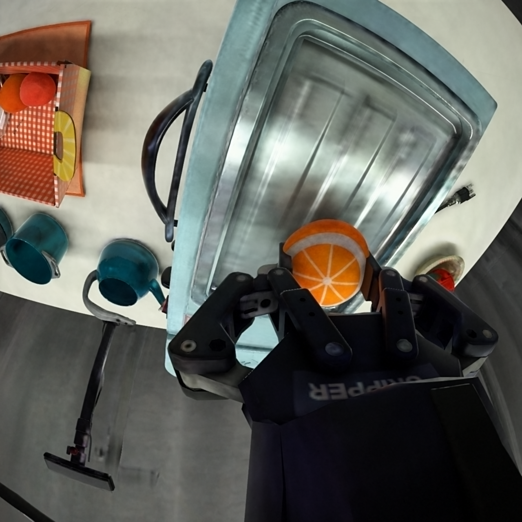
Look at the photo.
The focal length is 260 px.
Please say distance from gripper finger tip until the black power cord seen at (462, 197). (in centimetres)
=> about 40.7 centimetres
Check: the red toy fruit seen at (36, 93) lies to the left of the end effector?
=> yes
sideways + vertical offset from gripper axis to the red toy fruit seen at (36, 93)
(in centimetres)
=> 31.8 centimetres to the left, 17.4 centimetres up
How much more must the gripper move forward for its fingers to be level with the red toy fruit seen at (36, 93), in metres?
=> about 0.084 metres
